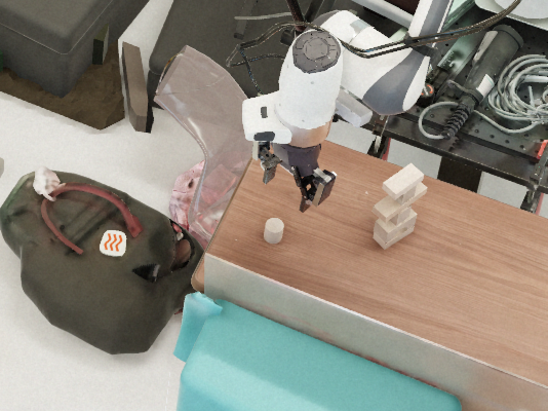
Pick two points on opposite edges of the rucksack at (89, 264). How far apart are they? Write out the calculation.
Physical span ~ 28.1 cm
Edge pixels: (55, 326), (129, 194)
Span in the image = sqrt((129 - 55)**2 + (326 - 194)**2) = 151 px
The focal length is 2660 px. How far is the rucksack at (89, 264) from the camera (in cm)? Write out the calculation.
Depth = focal length * physical span / span in the image = 2660 * 28.1 / 151 = 495.0 cm
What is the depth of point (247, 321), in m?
3.984
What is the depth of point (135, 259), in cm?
481.5
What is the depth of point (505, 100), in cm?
431.6
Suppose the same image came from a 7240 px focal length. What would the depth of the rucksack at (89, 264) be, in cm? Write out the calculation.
Depth = focal length * physical span / span in the image = 7240 * 28.1 / 151 = 1347.3 cm
